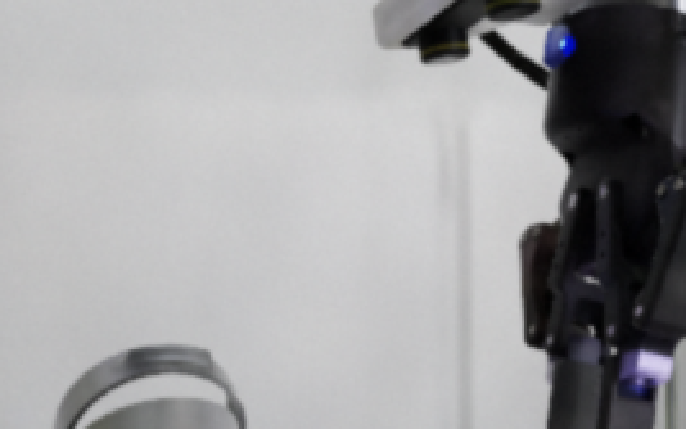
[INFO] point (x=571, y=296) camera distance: 47.2 centimeters
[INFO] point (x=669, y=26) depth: 44.9 centimeters
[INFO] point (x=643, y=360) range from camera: 42.0 centimeters
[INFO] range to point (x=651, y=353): 42.2 centimeters
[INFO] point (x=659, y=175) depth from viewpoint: 43.2 centimeters
